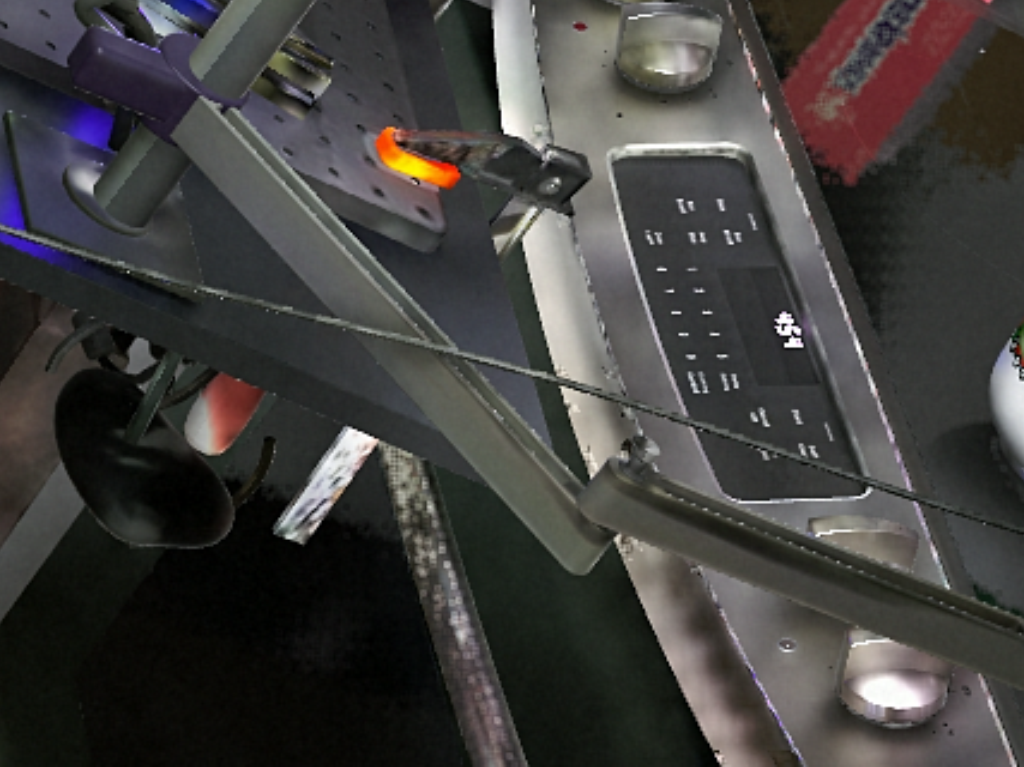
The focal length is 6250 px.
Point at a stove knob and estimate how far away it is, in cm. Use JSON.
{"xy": [679, 34], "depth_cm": 323.0}
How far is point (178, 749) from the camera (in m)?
3.360
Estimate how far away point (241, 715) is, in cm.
331.2
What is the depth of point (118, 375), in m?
2.942
